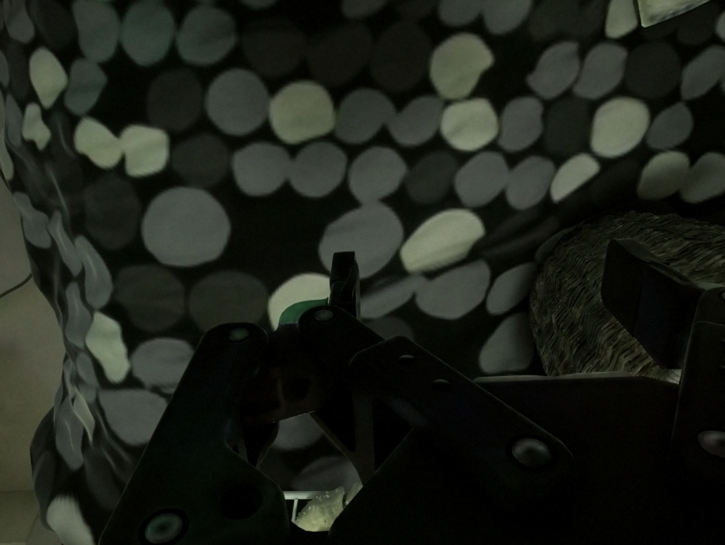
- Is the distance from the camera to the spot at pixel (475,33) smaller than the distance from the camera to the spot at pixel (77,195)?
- yes
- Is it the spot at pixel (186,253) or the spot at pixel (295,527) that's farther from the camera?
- the spot at pixel (186,253)
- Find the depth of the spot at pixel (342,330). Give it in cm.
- about 11.1 centimeters
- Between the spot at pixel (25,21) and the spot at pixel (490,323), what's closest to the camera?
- the spot at pixel (25,21)
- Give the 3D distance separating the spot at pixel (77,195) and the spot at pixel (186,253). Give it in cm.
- about 13.0 centimeters
